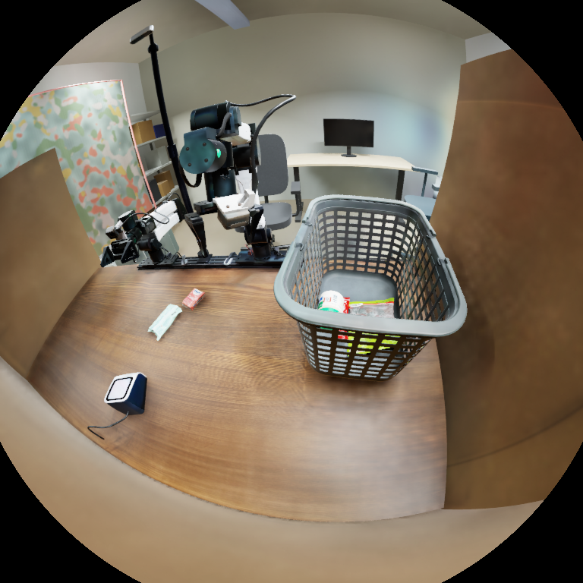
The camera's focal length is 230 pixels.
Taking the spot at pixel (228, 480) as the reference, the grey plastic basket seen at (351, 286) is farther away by 0.340 metres.
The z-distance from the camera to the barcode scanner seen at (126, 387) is 0.447 metres.
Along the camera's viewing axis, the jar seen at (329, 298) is 0.560 metres out.
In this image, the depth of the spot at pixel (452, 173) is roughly 0.476 metres.
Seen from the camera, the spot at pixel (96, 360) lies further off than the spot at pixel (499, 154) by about 0.305 metres.
